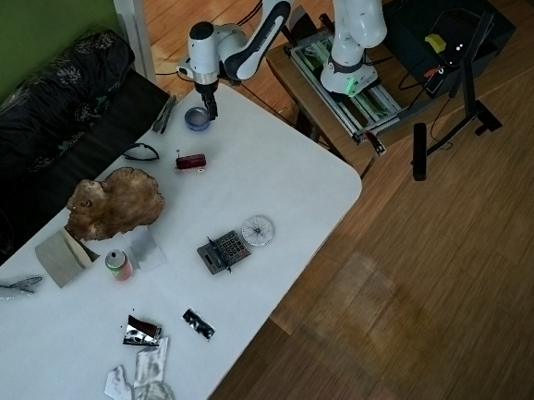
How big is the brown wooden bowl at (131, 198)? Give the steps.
Real size ≈ 29.1 cm
Edge pixels: (69, 217), (157, 190)
Apparent size = √((157 - 69)² + (217 - 190)²) = 92 px
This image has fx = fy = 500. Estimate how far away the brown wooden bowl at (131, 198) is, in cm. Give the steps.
Distance = focal length · real size / apparent size = 500 · 29.1 / 92 = 158.2 cm
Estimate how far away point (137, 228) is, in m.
1.656
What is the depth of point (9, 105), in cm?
189.0
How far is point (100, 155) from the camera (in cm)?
202.7
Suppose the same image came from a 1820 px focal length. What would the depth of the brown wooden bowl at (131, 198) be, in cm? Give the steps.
Distance = focal length · real size / apparent size = 1820 · 29.1 / 92 = 575.7 cm
